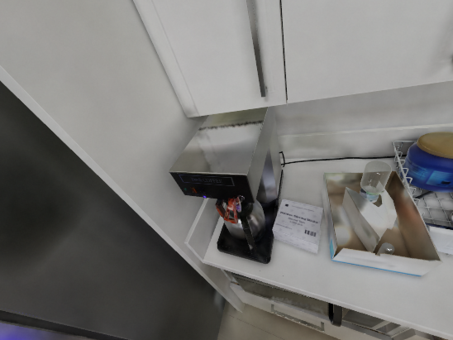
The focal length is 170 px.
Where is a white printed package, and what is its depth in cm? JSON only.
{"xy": [307, 229], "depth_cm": 60.9}
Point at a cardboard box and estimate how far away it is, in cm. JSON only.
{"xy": [388, 222], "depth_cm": 50.0}
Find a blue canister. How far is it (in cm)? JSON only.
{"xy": [428, 174], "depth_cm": 59.1}
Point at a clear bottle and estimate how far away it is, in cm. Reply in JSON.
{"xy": [373, 177], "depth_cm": 50.8}
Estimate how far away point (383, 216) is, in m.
0.516
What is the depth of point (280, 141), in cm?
92.0
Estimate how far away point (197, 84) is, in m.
0.533
